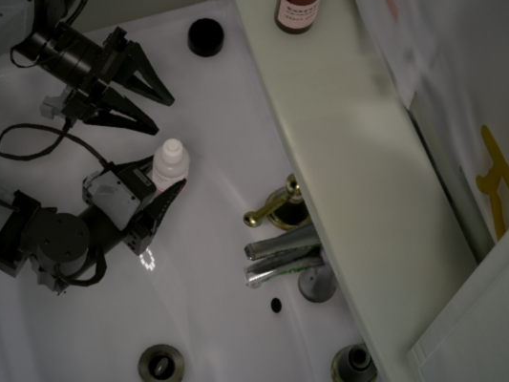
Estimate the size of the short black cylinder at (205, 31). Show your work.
Real span ~ 5.4 cm
Endpoints: (205, 18), (205, 57)
Span in the image = 57 - 18 = 39 px
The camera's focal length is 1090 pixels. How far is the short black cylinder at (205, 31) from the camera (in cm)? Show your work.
Depth = focal length * real span / span in the image = 1090 * 5.4 / 39 = 150.9 cm
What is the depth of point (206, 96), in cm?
148.5
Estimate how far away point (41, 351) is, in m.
1.35
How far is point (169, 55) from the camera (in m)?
1.51
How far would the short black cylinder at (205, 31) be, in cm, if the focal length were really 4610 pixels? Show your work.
Depth = focal length * real span / span in the image = 4610 * 5.4 / 39 = 638.3 cm
